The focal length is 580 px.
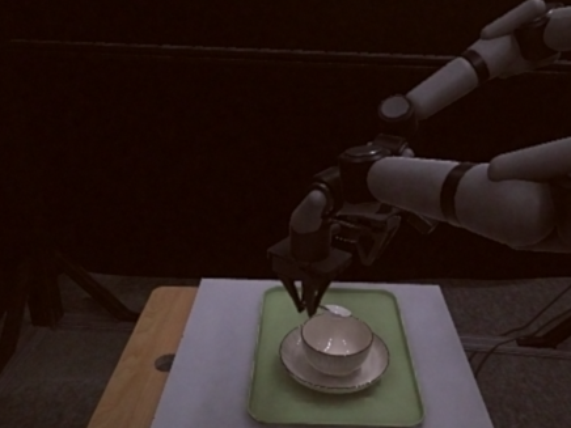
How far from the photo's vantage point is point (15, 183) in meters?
1.85

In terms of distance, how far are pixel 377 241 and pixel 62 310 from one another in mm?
1512

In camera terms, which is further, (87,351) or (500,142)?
(500,142)

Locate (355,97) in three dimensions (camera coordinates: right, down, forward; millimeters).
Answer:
(236, -391, 1941)

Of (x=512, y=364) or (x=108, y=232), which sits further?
(x=108, y=232)

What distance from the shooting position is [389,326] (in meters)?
1.06

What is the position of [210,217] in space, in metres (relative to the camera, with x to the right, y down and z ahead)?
(-0.271, 0.014, 2.113)

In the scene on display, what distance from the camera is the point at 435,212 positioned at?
1.897 feet

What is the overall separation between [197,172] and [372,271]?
75.2 cm

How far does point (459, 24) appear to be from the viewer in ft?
6.32

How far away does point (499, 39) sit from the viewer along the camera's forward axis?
97.6 centimetres

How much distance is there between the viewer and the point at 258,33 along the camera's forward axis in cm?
186.6

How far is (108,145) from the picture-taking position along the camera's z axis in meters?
2.04

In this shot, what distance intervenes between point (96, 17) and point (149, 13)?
0.17 meters

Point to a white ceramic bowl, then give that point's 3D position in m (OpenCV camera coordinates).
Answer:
[349,348], at (0.106, 0.225, 0.964)

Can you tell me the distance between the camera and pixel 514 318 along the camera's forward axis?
2.16 metres

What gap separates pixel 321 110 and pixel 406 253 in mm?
659

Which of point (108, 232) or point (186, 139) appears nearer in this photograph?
point (186, 139)
